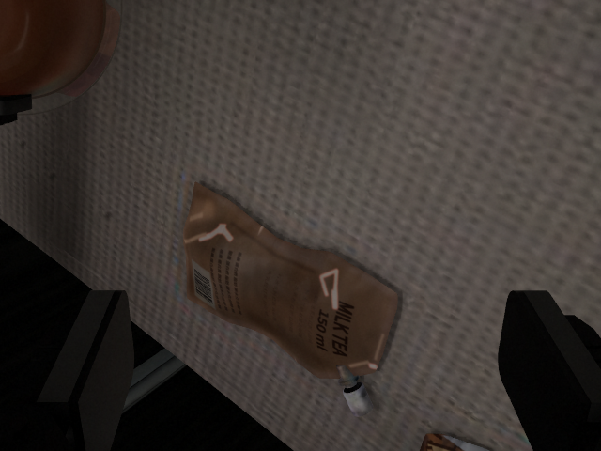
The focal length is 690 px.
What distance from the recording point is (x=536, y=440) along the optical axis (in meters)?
0.129

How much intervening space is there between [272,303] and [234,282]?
0.117 ft

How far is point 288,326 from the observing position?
0.510m

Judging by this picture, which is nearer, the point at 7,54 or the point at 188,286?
the point at 7,54

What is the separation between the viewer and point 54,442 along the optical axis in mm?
99

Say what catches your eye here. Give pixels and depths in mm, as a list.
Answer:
- brown drink pouch (291, 308): 496 mm

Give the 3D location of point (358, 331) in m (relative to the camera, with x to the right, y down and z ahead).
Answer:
(0.040, 0.073, 0.477)

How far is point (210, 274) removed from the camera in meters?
0.532

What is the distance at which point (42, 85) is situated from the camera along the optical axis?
0.258 metres

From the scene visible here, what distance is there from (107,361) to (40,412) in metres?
0.023

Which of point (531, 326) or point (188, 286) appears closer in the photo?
point (531, 326)

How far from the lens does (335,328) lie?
48.1cm

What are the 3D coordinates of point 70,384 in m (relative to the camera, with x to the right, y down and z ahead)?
(-0.038, 0.026, 0.112)

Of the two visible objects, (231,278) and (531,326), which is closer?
(531,326)

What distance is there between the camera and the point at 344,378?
1.653 feet

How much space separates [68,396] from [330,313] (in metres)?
0.375

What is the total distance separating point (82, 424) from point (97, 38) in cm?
20.4

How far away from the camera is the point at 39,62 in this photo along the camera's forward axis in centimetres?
24.2
